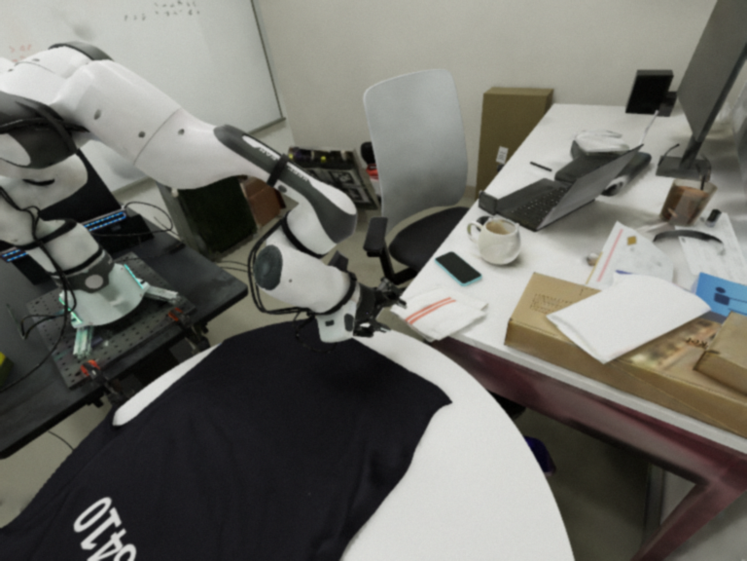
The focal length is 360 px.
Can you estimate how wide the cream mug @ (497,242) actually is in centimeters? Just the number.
14.6

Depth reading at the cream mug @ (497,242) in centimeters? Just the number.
95.0

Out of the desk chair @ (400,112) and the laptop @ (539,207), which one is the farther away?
desk chair

